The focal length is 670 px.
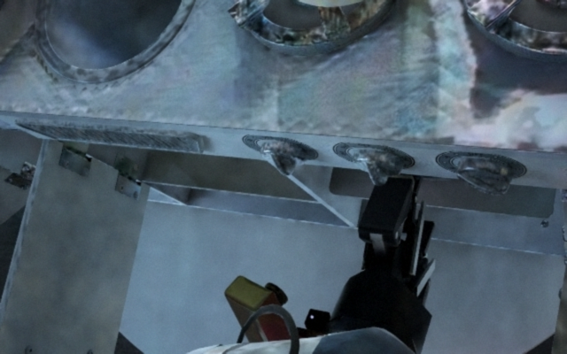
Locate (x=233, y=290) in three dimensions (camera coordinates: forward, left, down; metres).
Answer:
(0.496, 0.037, 0.084)

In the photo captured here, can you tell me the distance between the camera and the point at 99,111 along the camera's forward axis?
53.1 cm

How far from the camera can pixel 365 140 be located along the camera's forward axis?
440 mm

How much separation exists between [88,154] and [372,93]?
0.40m

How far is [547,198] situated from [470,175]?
0.20 m

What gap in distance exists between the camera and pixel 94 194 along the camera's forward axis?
0.74 metres

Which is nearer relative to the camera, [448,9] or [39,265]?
[448,9]

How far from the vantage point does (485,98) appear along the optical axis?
413 mm

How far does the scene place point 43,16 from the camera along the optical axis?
1.926 ft

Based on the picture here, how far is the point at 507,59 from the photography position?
1.364 feet

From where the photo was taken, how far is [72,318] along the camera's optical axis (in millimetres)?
715

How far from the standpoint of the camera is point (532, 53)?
402 millimetres

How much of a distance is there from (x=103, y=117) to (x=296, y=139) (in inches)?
6.21

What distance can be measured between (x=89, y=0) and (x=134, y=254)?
31.7 centimetres

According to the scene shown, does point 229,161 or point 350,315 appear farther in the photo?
point 229,161

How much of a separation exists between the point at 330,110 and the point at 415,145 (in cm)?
6.3

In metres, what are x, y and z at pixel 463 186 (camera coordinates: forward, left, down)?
(0.641, -0.172, 0.009)

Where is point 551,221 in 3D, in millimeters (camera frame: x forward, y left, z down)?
(736, -293, 49)

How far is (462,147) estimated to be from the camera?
1.354 feet

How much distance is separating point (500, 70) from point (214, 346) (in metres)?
0.24

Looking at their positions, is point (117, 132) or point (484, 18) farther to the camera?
point (117, 132)

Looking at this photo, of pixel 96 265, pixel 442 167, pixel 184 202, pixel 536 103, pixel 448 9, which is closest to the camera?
pixel 536 103

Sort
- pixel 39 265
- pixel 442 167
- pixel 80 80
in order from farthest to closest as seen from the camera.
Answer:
pixel 39 265 → pixel 80 80 → pixel 442 167
